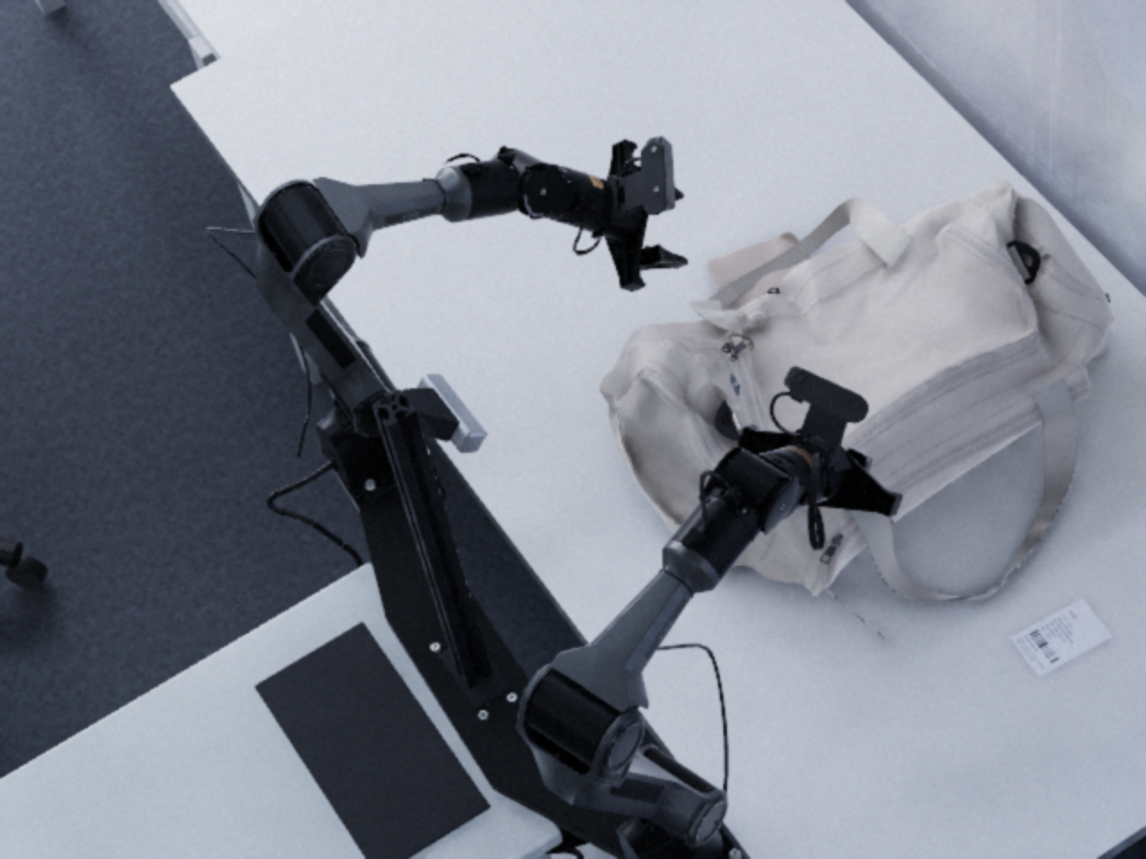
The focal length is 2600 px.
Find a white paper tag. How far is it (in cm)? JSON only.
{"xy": [1046, 643], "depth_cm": 266.3}
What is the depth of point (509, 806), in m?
2.651
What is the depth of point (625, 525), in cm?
280.6
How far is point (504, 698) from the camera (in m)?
2.703
